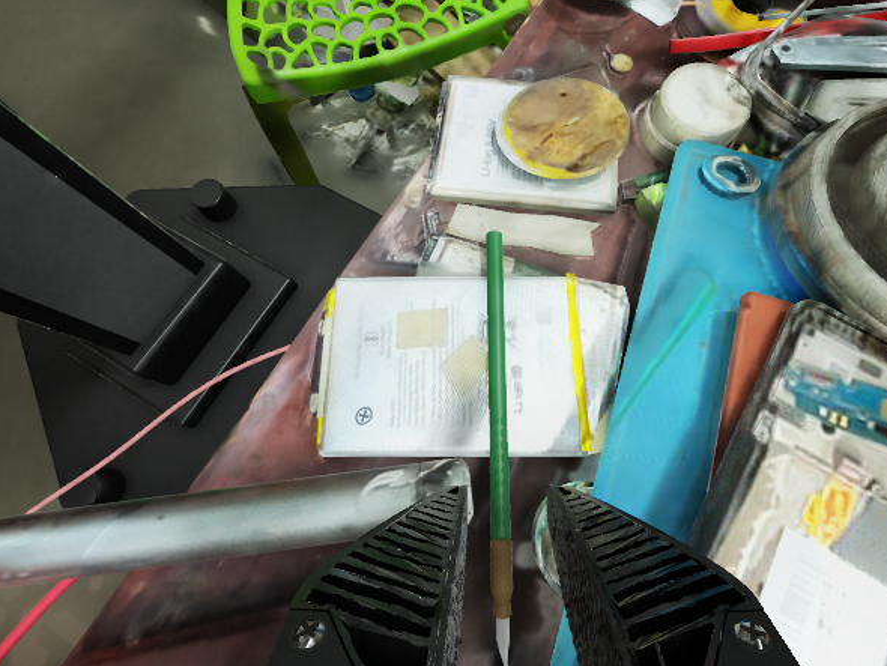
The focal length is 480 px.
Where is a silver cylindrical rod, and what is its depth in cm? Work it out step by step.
Location: (190, 514)
Edge pixels: (180, 493), (189, 562)
Size in pixels = √((189 - 180)² + (562 - 493)²) = 70 px
Real size ≈ 2.1 cm
Depth = focal length × real size / size in pixels = 480 × 2.1 / 70 = 14.4 cm
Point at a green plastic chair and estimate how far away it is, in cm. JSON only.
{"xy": [357, 72], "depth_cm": 69.4}
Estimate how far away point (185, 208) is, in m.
0.778
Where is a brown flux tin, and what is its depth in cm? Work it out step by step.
Location: (558, 139)
Edge pixels: (496, 127), (629, 127)
Size in pixels = 629 - 496 = 133 px
Real size ≈ 5.7 cm
Depth = focal length × real size / size in pixels = 480 × 5.7 / 133 = 20.6 cm
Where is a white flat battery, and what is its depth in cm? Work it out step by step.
Location: (414, 343)
Edge pixels: (396, 276), (399, 456)
Size in pixels = √((399 - 396)² + (456 - 276)²) = 180 px
Real size ≈ 6.7 cm
Depth = focal length × real size / size in pixels = 480 × 6.7 / 180 = 17.9 cm
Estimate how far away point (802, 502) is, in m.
0.133
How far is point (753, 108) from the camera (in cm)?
20.2
